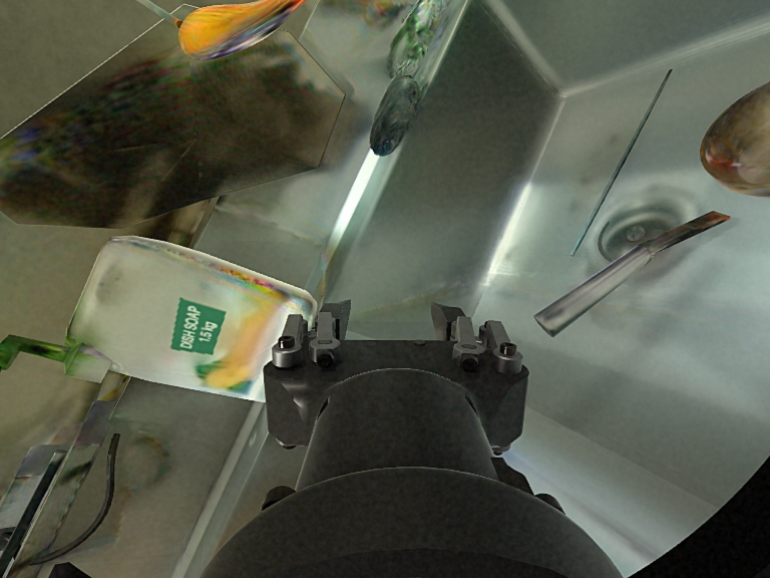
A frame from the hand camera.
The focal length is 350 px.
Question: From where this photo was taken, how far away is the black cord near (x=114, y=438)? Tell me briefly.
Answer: The depth is 42.3 cm.

